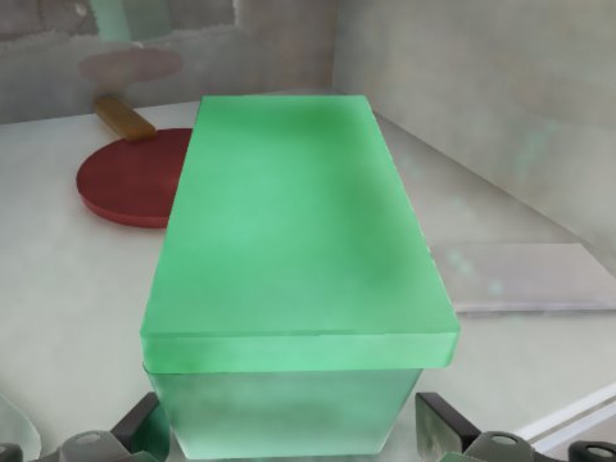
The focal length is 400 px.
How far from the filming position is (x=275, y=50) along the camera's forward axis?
1.585ft

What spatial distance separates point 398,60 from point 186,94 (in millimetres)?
242

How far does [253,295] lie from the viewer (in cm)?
10.6

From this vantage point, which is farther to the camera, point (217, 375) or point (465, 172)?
point (465, 172)

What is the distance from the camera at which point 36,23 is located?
1.205 feet

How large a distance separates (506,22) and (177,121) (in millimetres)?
311

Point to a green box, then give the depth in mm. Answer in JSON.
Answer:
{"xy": [249, 298], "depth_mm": 105}

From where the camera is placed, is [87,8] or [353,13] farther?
[353,13]

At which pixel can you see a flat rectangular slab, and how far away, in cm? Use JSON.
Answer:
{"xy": [537, 266], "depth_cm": 24.3}

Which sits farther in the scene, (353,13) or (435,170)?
(353,13)

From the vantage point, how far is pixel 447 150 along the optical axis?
0.377m

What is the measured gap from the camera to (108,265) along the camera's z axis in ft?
0.778

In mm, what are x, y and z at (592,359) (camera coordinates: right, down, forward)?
(136, 62, 202)

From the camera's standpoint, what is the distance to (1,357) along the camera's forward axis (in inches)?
7.16

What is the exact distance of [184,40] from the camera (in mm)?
432

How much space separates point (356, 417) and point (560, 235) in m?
0.225

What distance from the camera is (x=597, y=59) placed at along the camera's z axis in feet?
0.819

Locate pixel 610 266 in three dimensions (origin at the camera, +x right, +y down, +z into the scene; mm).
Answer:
(186, 22, 260)
